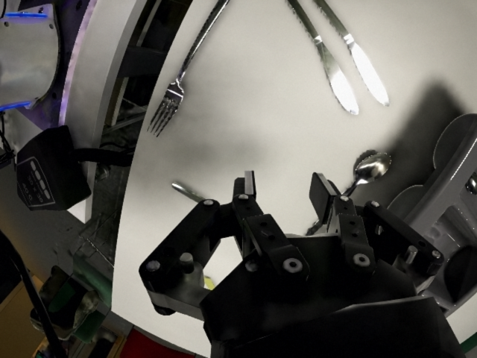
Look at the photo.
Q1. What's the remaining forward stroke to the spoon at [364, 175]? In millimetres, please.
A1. I'd say 103mm.

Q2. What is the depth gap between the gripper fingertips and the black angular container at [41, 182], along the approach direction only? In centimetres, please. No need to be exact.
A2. Something like 9cm.

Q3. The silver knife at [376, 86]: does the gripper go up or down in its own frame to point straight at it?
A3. Shift up.

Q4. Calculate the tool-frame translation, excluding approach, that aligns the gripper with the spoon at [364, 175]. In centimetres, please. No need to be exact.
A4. It's 14cm right and 4cm down.

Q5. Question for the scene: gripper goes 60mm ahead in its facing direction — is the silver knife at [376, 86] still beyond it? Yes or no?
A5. yes

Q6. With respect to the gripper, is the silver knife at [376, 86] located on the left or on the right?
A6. Right, as far as I can tell.

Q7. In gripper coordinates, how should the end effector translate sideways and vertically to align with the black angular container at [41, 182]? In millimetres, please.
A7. You'd move 365mm left and 48mm down.

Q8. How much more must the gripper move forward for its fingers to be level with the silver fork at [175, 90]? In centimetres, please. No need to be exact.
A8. Around 14cm forward.

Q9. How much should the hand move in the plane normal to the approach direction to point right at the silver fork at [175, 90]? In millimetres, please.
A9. You'd move 117mm left and 64mm up.

